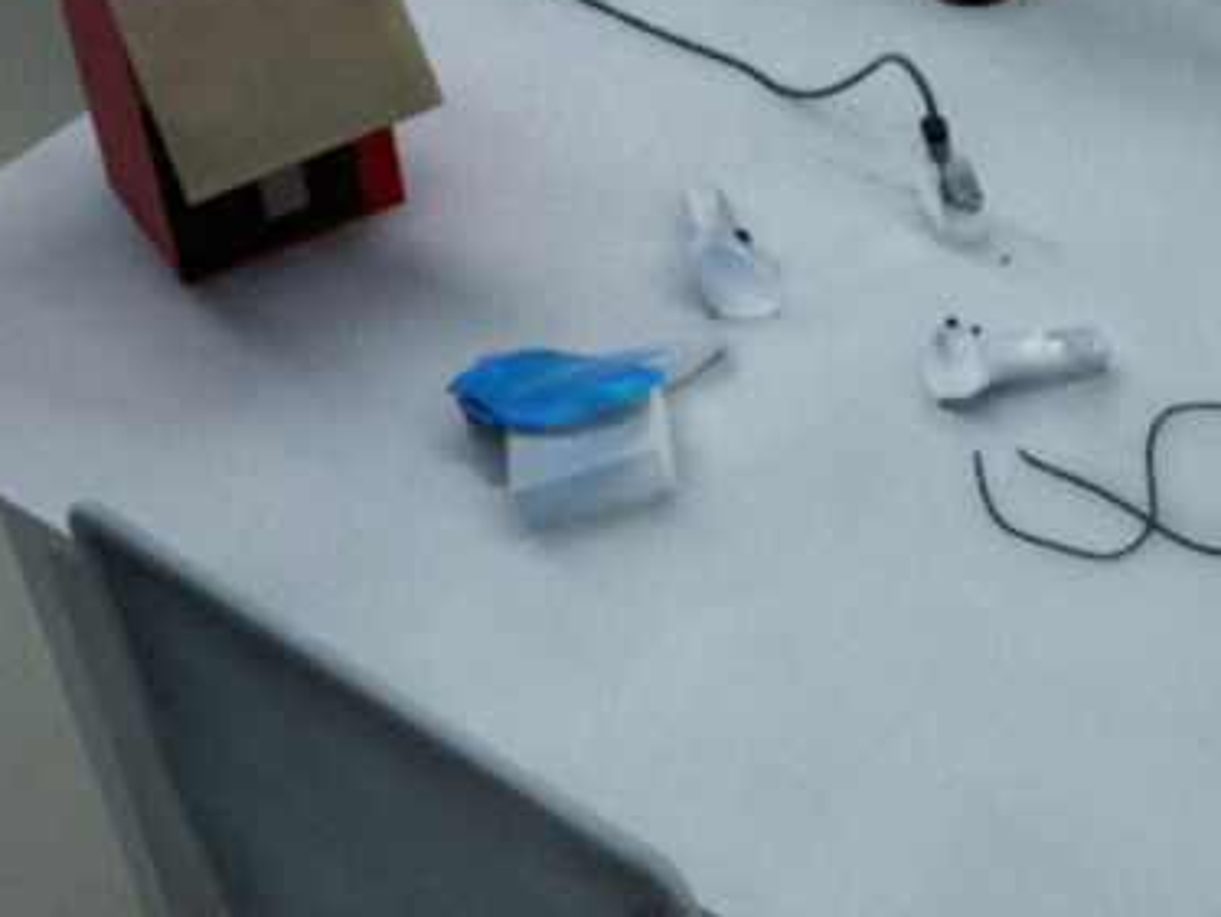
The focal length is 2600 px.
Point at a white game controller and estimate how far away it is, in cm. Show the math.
Location: (971, 354)
Edges: (923, 357), (1110, 357)
Size in the image = 1110 − 923 = 187 px
Real size ≈ 12.7 cm
Depth = focal length × real size ÷ size in the image = 2600 × 12.7 ÷ 187 = 176.6 cm
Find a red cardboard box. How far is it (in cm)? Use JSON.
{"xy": [204, 79], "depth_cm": 174.3}
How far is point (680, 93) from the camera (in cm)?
206.9
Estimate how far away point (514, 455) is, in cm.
169.2
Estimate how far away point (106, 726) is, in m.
2.178
